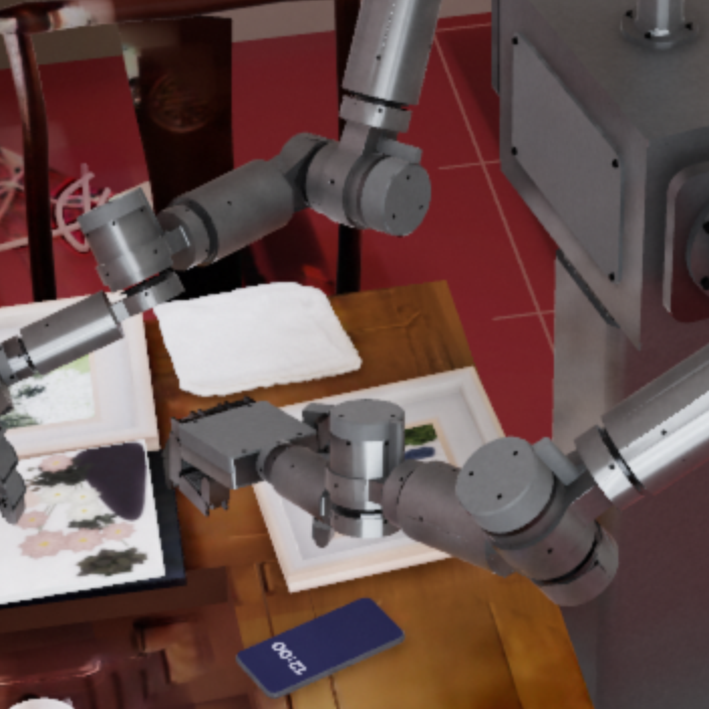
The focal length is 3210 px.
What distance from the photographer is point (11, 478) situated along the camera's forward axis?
10.084 feet

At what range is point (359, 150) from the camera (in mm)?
3165

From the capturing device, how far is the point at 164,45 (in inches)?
143.55

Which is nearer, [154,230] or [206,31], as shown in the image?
[154,230]

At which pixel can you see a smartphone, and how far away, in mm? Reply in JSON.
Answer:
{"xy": [339, 641], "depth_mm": 3056}

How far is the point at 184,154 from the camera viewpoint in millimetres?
3741

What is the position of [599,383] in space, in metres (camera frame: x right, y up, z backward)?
(0.228, -0.027, -2.996)

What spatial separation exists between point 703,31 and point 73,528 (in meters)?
0.808

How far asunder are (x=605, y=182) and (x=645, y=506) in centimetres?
40.5

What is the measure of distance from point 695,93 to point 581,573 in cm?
44.0

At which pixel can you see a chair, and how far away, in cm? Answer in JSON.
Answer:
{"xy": [178, 91], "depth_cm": 369.0}

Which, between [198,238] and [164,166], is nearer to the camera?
[198,238]

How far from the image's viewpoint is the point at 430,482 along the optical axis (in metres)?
2.726

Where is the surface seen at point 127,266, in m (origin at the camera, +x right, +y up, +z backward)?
(-0.214, 0.083, -3.039)

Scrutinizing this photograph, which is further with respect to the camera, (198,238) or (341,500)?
(198,238)

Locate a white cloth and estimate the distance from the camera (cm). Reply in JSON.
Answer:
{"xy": [293, 351], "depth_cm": 341.7}

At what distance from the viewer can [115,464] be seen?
323.2cm

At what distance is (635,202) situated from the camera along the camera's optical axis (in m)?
2.760

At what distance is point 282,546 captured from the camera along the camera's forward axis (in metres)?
3.145

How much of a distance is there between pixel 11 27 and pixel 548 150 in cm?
87.6
